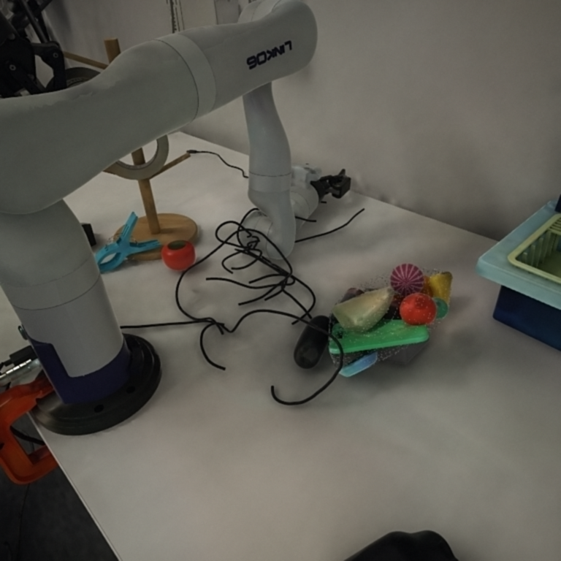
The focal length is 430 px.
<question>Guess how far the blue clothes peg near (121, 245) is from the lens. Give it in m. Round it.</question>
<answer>0.75</answer>
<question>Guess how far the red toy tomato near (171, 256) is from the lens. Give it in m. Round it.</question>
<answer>0.73</answer>
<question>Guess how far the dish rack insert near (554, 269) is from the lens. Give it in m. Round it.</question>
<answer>0.63</answer>
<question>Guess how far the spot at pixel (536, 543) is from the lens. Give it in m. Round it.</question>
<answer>0.39</answer>
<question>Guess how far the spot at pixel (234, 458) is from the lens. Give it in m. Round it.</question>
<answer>0.46</answer>
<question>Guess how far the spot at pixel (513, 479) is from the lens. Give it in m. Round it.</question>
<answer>0.43</answer>
